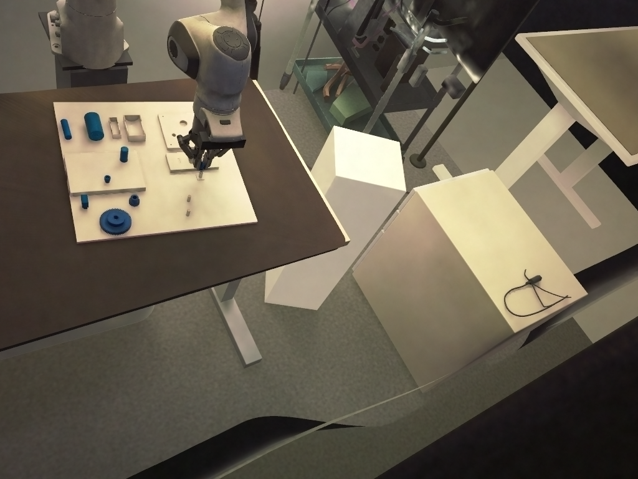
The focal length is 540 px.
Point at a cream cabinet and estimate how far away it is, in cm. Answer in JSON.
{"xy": [465, 257], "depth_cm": 172.6}
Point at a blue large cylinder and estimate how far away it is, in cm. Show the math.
Pixel: (90, 118)
Edges: (90, 112), (97, 140)
Apparent span = sqrt((97 - 90)**2 + (140 - 112)**2) = 29 px
True span ~ 6.6 cm
Depth = focal length * true span / apparent span = 540 * 6.6 / 29 = 122.9 cm
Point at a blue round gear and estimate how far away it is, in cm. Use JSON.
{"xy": [109, 224], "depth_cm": 109.2}
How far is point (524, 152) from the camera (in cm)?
239.2
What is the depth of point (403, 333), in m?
2.081
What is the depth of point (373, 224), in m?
1.679
